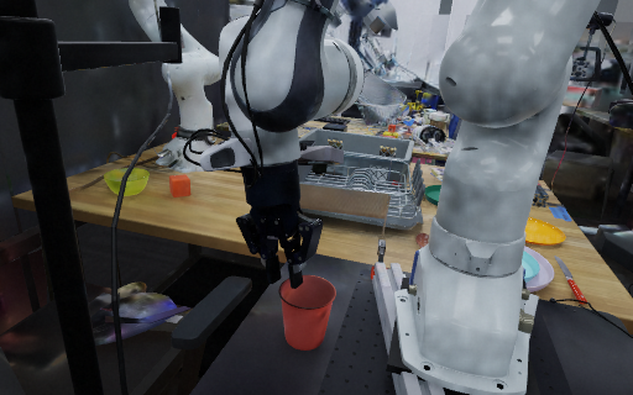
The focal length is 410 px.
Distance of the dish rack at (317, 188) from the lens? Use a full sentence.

The camera is separated from the dish rack at (317, 188) by 1014 millimeters.

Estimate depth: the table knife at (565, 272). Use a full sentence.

The distance from the camera to the table knife at (565, 272) comes out to 919 millimeters.

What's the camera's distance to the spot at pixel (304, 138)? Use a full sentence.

Relative to the camera, the spot at pixel (304, 138) sits at a depth of 1466 millimeters.

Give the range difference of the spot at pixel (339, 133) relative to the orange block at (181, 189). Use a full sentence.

The depth of the spot at pixel (339, 133) exceeds that of the orange block at (181, 189) by 413 millimeters.

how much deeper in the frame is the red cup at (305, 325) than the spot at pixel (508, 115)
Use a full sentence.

Seen from the camera, the red cup at (305, 325) lies further off than the spot at pixel (508, 115) by about 169 millimeters.

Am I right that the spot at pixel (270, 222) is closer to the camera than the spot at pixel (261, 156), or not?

no

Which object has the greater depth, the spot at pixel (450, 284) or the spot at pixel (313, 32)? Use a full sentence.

Comparing how far the spot at pixel (450, 284) and the spot at pixel (313, 32) are from the camera, the farther is the spot at pixel (450, 284).

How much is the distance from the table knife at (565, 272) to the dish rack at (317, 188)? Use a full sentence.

Between the table knife at (565, 272) and the dish rack at (317, 188), the distance is 603 millimeters.

